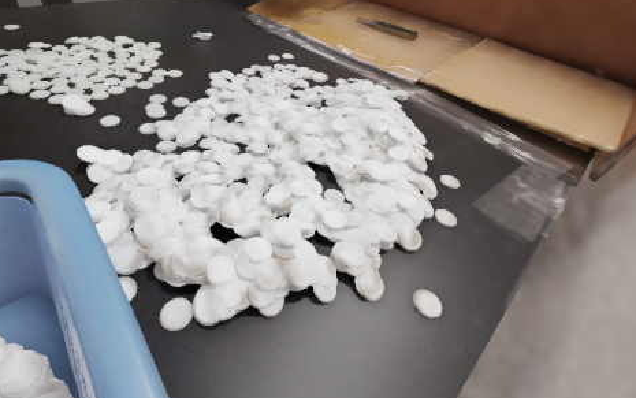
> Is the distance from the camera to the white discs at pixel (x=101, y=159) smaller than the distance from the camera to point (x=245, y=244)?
no
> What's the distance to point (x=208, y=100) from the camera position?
about 27 centimetres
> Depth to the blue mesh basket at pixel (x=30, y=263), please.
about 12 centimetres
